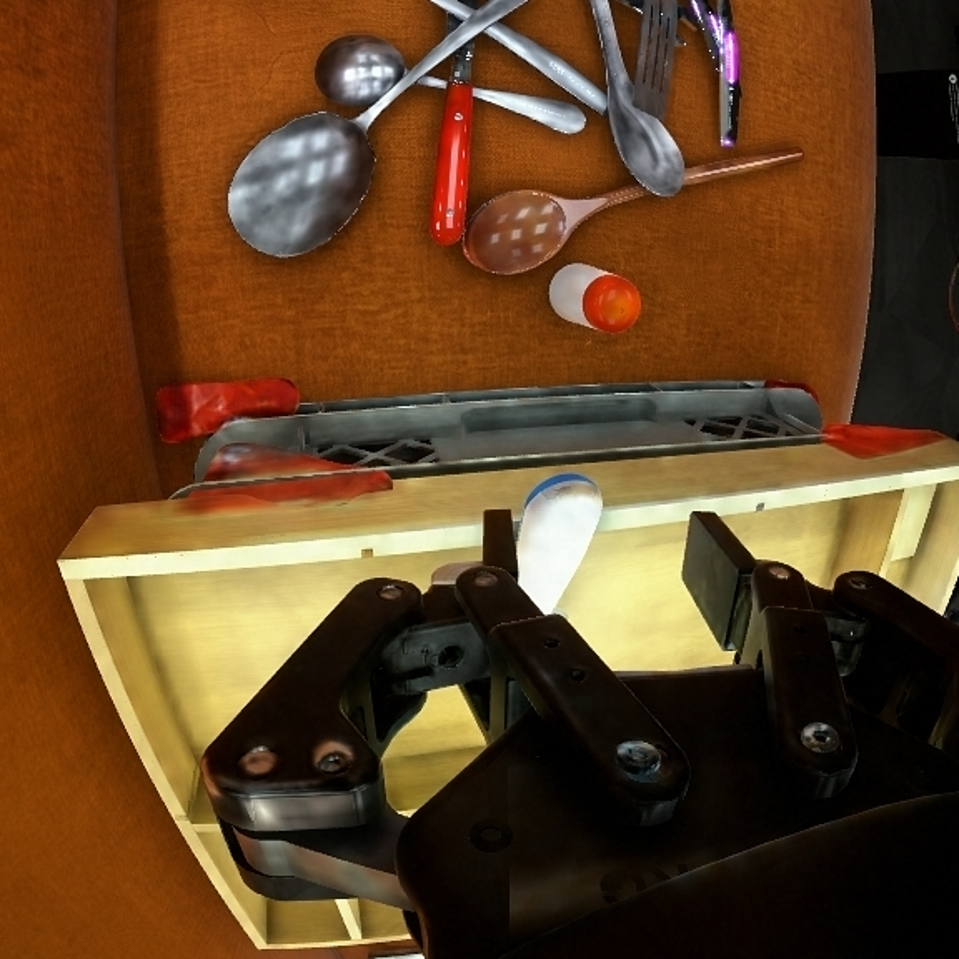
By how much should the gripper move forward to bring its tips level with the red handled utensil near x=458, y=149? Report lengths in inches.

6 in

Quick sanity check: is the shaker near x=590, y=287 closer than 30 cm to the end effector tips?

Yes

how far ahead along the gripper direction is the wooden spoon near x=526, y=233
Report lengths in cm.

18 cm

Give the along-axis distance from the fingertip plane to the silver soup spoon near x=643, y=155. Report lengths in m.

0.19 m

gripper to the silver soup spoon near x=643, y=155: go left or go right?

Right

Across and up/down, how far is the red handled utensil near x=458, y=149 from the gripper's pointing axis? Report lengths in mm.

45 mm left / 136 mm up

